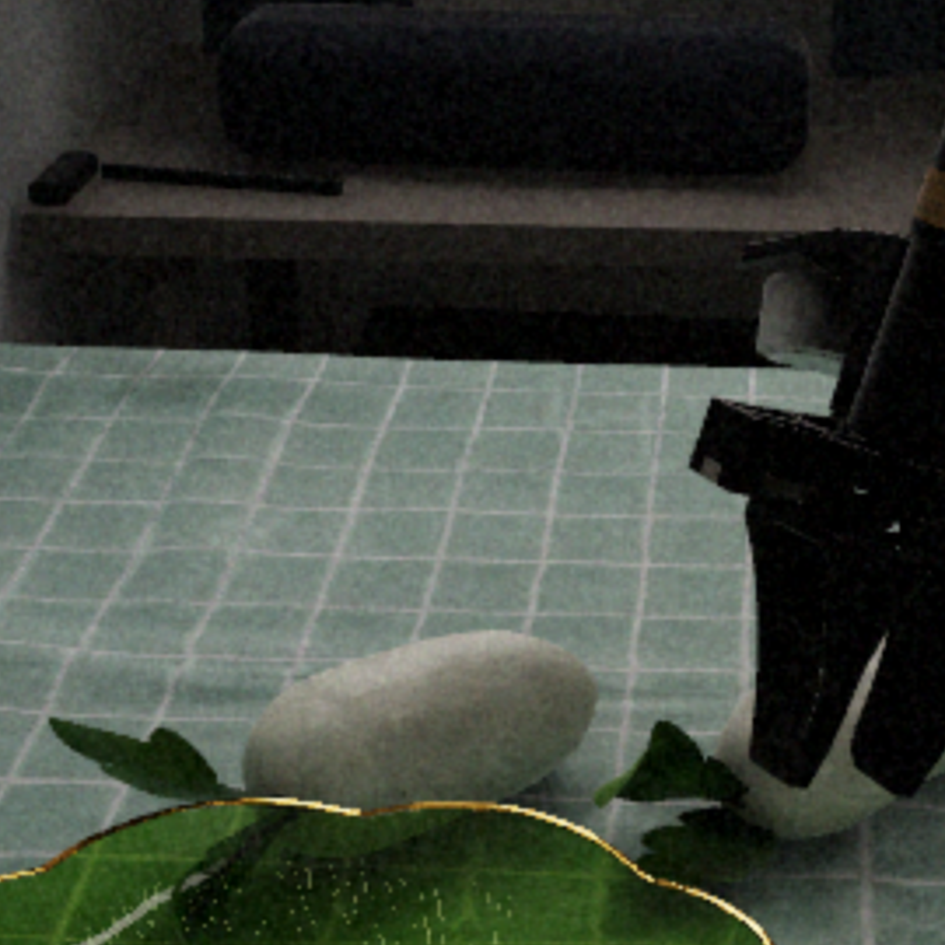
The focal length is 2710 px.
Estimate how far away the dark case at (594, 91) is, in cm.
161.5
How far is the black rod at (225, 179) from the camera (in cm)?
167.5
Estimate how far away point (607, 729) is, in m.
0.910
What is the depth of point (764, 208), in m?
1.587
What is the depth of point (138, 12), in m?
1.870
